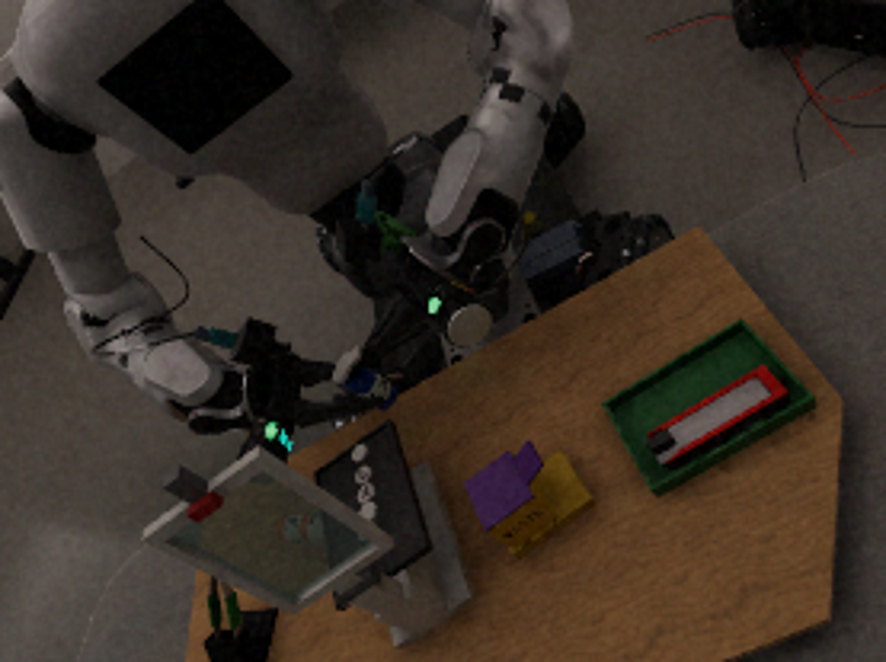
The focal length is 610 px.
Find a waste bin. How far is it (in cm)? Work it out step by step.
Pixel: (513, 516)
Edges: (500, 457), (554, 533)
Apparent size = sqrt((554 - 500)^2 + (533 - 457)^2) = 93 px
Real size ≈ 7.2 cm
Depth = focal length * real size / apparent size = 610 * 7.2 / 93 = 47.2 cm
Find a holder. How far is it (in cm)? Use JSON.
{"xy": [241, 660], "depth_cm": 52.1}
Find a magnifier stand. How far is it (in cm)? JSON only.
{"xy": [388, 564], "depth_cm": 45.3}
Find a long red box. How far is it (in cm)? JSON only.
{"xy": [772, 401], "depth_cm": 42.7}
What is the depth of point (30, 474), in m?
1.818
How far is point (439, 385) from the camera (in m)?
0.624
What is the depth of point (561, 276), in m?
0.980
